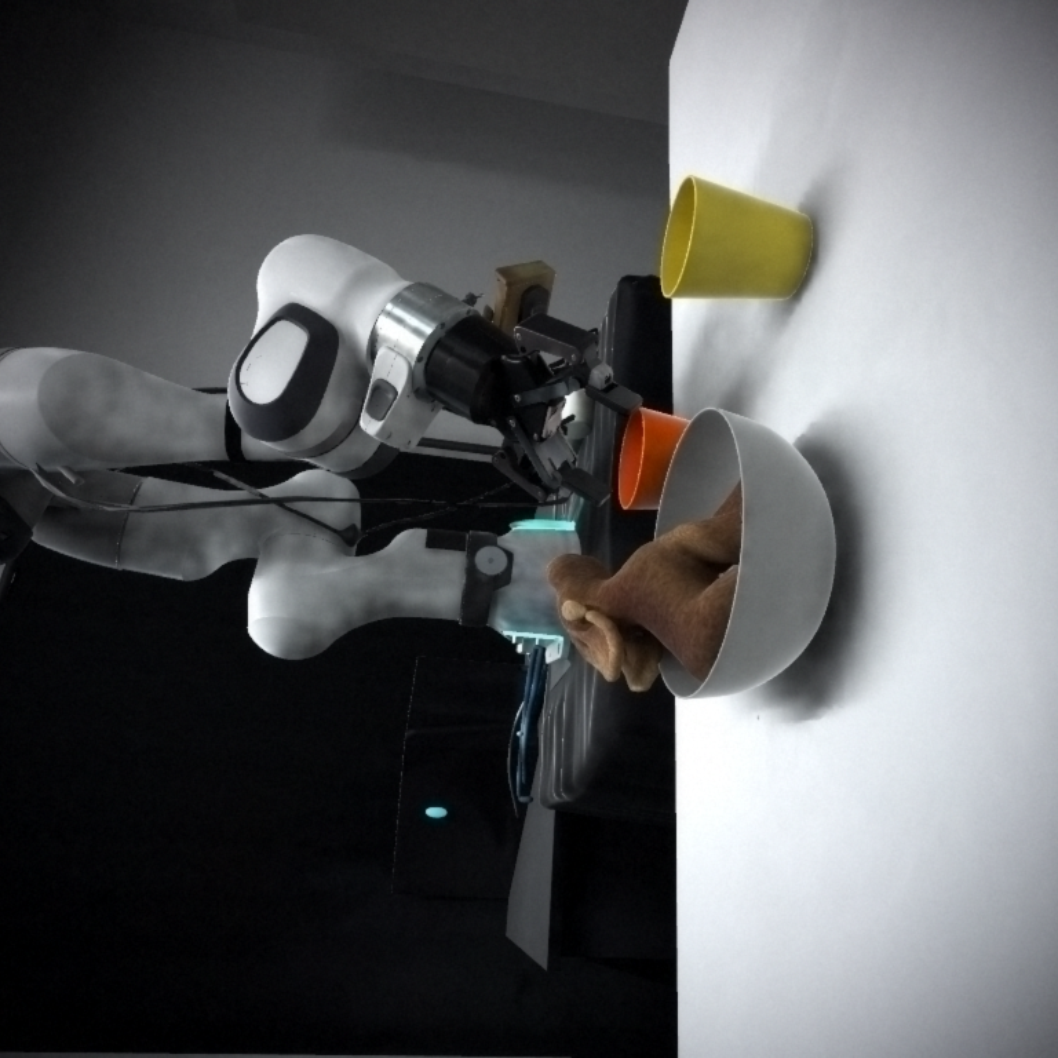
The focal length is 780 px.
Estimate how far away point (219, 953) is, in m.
1.956
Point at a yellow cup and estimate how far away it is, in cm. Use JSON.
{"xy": [732, 239], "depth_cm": 48.6}
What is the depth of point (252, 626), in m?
0.884
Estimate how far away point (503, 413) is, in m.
0.620
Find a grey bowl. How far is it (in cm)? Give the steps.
Pixel: (773, 469)
Edge pixels: (741, 416), (750, 688)
Size in the image = √((750 − 741)² + (688 − 416)²) = 272 px
Physical size ≈ 14.5 cm
Distance from the camera = focal length × physical size / size in the image = 780 × 14.5 / 272 = 41.6 cm
